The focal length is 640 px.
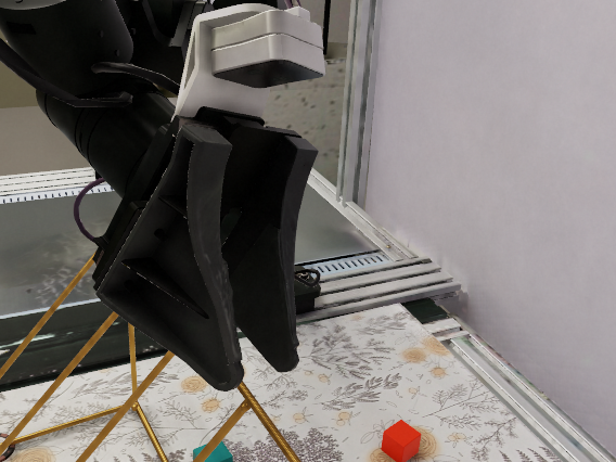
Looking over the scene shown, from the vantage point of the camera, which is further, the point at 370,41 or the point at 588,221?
the point at 370,41

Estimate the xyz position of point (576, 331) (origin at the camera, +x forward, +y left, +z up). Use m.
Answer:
(0.742, -0.313, -0.117)

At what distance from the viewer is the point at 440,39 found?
894 mm

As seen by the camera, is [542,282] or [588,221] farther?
[542,282]

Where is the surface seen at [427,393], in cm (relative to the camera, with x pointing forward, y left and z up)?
(70.5, -13.3, -17.9)

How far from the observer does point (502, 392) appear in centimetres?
74.1

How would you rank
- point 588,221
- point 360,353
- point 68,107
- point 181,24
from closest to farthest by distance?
1. point 68,107
2. point 181,24
3. point 588,221
4. point 360,353

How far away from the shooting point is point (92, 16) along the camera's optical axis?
306 millimetres

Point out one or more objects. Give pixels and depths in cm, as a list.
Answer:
- red cube (400, 448): 60.2 cm

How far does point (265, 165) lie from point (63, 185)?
0.91m

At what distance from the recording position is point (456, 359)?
29.99 inches

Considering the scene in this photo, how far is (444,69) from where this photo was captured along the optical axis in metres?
0.90

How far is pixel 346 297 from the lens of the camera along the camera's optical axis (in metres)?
0.87

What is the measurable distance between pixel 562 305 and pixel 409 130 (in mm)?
376

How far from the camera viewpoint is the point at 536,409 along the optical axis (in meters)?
0.71

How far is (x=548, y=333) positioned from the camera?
0.79 metres

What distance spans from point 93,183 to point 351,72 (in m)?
0.50

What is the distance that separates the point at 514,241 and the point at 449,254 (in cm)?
15.0
